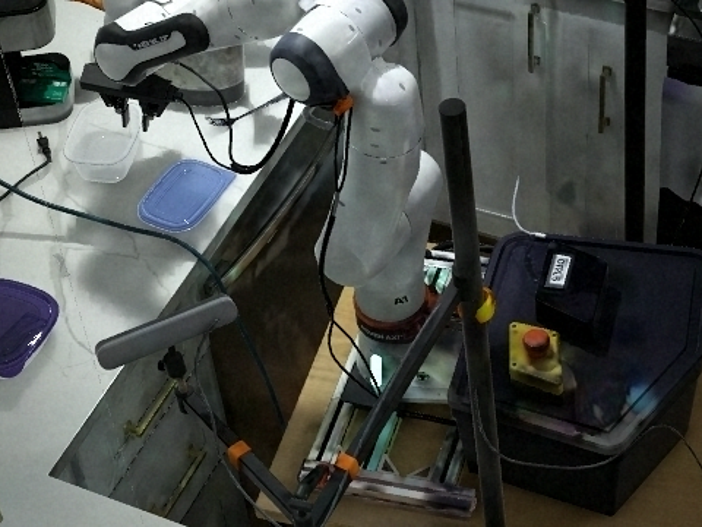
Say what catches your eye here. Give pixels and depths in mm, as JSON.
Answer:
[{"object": "black box", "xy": [584, 274], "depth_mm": 2665}, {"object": "purple food container", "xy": [18, 318], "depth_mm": 2738}, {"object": "emergency stop box", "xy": [533, 382], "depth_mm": 2557}, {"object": "blue oblong lid", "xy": [204, 188], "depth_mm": 2962}]

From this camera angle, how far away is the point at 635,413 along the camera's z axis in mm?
2547

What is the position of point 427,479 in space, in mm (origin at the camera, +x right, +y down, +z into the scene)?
(118, 332, 2706)

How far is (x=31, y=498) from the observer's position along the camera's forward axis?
2.563 meters

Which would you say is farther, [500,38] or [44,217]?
[500,38]

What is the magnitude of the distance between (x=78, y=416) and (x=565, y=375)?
0.735 meters

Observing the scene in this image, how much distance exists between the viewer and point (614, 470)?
2.560 metres

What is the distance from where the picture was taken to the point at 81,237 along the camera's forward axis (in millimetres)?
2911

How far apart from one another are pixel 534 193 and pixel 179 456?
110.1 centimetres

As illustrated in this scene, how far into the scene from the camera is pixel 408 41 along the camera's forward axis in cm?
349.8

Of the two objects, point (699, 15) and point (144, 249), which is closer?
point (144, 249)

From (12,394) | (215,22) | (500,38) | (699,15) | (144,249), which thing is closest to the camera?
(215,22)

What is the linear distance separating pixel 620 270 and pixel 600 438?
329 mm

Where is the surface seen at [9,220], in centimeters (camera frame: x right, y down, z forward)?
(-57.2, -7.2, 295.3)

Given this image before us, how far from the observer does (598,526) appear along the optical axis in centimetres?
265.2

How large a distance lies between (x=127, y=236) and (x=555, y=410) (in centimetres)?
79.2

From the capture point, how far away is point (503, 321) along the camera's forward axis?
8.824 ft

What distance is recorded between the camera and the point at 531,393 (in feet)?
8.455
